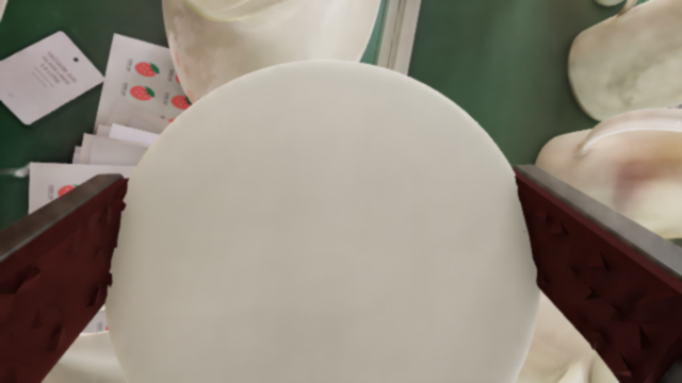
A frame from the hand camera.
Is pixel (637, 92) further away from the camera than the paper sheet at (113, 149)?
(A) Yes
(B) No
(A) Yes
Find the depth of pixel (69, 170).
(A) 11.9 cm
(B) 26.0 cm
(B) 26.0 cm
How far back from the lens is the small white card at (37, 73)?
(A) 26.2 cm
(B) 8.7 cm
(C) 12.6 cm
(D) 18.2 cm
(A) 26.2 cm
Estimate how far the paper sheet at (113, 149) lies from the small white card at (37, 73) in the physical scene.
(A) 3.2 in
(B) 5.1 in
(A) 3.2 in
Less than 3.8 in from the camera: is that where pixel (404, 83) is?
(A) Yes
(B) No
(A) Yes
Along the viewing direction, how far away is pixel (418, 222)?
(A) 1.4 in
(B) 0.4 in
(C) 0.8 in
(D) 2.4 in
(D) 2.4 in
